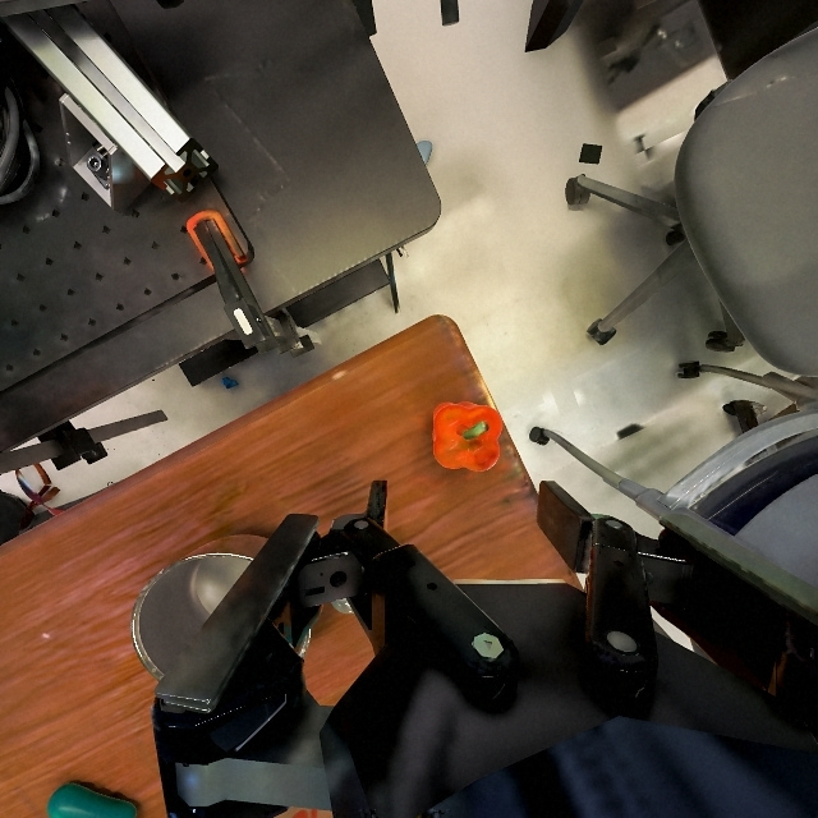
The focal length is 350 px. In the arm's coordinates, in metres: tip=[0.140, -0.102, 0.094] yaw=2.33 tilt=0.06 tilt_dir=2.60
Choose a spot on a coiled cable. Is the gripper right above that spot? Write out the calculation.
Coiled cable: pixel (9, 145)
Spot straight below the gripper: (440, 454)
Gap right in the picture ≈ -0.281 m
Gap up in the picture ≈ 0.195 m
Picture right, in the arm's axes = (cos(yaw), sin(yaw)) = (cos(2.33), sin(2.33)) = (-0.688, 0.725)
Picture up, in the arm's axes = (-sin(yaw), cos(yaw)) = (-0.725, -0.688)
Move = gap right × picture right + gap up × picture up = -0.281 × (-0.688, 0.725) + 0.195 × (-0.725, -0.688) = (0.052, -0.338) m
Goal = tip + move = (0.140, -0.102) + (0.052, -0.338) = (0.192, -0.440) m
Distance to move = √(0.052² + (-0.338)²) = 0.342 m
Lined up (within 0.02 m)? 0.342 ≥ 0.02, so no
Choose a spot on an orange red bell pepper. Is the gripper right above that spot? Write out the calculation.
Orange red bell pepper: pixel (455, 431)
Spot straight below the gripper: (440, 454)
Gap right in the picture ≈ 0.009 m
Gap up in the picture ≈ 0.016 m
Picture right, in the arm's axes = (cos(yaw), sin(yaw)) = (cos(2.33), sin(2.33)) = (-0.688, 0.725)
Picture up, in the arm's axes = (-sin(yaw), cos(yaw)) = (-0.725, -0.688)
Move = gap right × picture right + gap up × picture up = 0.009 × (-0.688, 0.725) + 0.016 × (-0.725, -0.688) = (-0.018, -0.004) m
Goal = tip + move = (0.140, -0.102) + (-0.018, -0.004) = (0.122, -0.106) m
Distance to move = √((-0.018)² + (-0.004)²) = 0.018 m
Lined up (within 0.02 m)? 0.018 < 0.02, so yes
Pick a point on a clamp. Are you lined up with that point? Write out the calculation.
Clamp: pixel (205, 229)
Spot straight below the gripper: (440, 454)
Gap right in the picture ≈ -0.164 m
Gap up in the picture ≈ 0.149 m
Picture right, in the arm's axes = (cos(yaw), sin(yaw)) = (cos(2.33), sin(2.33)) = (-0.688, 0.725)
Picture up, in the arm's axes = (-sin(yaw), cos(yaw)) = (-0.725, -0.688)
Move = gap right × picture right + gap up × picture up = -0.164 × (-0.688, 0.725) + 0.149 × (-0.725, -0.688) = (0.005, -0.221) m
Goal = tip + move = (0.140, -0.102) + (0.005, -0.221) = (0.145, -0.323) m
Distance to move = √(0.005² + (-0.221)²) = 0.221 m
Lined up (within 0.02 m)? 0.221 ≥ 0.02, so no
